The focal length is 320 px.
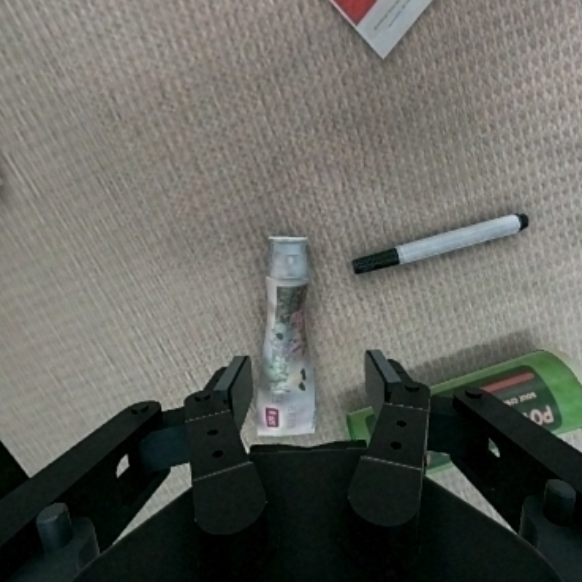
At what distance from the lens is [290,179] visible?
0.881ft

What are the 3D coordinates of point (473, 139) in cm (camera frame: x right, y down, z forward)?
(14.8, -12.0, 25.4)

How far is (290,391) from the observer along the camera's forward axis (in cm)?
26.8

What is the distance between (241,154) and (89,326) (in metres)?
0.204

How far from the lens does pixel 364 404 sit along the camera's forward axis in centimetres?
30.0

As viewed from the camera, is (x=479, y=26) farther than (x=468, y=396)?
Yes

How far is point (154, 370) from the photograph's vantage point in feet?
1.006

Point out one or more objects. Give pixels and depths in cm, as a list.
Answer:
- white marker pen [418,252]: 25.6 cm
- toothpaste tube [290,268]: 24.3 cm

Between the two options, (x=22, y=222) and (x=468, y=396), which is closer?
(x=468, y=396)

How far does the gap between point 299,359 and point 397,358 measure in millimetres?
97

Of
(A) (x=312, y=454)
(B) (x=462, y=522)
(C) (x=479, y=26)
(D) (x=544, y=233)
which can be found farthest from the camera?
(D) (x=544, y=233)

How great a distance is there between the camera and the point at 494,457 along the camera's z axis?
96mm

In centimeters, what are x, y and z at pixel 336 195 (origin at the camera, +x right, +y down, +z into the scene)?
(3.9, -7.8, 26.8)

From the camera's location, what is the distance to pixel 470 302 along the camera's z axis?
0.276 meters

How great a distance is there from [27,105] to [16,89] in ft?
0.041

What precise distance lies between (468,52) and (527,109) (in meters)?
0.064

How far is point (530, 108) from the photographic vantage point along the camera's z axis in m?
0.247

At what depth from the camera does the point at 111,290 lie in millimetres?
295
